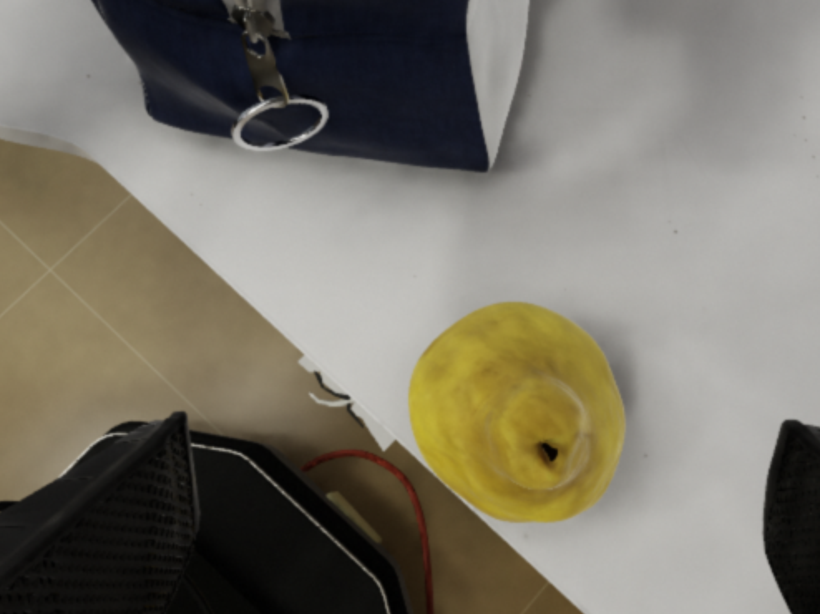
[request] What does the yellow pear measure across in meters? Round it. Tell me briefly.
[reply] 0.07 metres or so.
[request] How much distance separates the camera from the yellow pear in meters? Round it. Tell me briefly.
[reply] 0.19 metres.
